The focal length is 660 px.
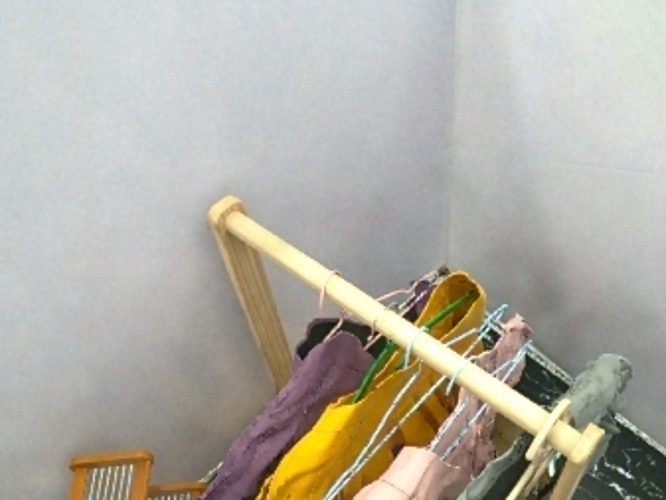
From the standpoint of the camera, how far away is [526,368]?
130.4 centimetres

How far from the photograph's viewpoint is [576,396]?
29.30 inches

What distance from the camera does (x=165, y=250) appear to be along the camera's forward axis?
890 millimetres

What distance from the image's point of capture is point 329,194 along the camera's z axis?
41.81 inches

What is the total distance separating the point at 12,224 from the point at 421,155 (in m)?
0.676

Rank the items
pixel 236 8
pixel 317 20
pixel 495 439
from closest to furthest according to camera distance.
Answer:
pixel 236 8, pixel 317 20, pixel 495 439

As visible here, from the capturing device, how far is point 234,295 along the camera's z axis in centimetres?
103.5

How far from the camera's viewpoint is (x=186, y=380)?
106.4cm

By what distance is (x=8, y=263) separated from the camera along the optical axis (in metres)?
0.747

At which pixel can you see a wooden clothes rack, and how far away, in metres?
(244,251), 0.922 metres

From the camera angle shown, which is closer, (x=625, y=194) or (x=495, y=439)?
(x=625, y=194)

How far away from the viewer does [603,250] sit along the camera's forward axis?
0.982 metres

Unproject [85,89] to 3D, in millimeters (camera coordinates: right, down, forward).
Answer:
(-235, -152, 704)

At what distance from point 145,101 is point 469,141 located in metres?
0.606

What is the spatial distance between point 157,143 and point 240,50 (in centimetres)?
14.3

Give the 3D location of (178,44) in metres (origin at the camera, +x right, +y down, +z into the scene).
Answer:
(-0.156, -0.212, 0.749)

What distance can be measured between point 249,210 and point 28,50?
0.367 m

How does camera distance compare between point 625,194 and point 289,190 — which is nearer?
point 625,194
